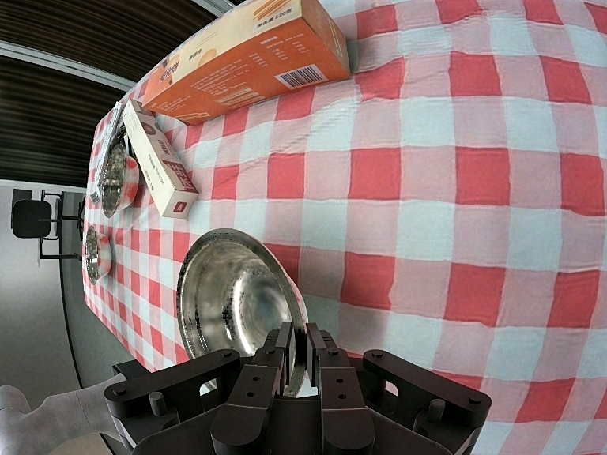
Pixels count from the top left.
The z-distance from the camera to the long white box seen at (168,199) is twenty-seven centimetres.
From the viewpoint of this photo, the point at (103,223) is fifty-two centimetres away.
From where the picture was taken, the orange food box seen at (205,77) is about twenty centimetres away.
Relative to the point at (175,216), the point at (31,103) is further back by sixteen centimetres.
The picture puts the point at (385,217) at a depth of nineteen centimetres.
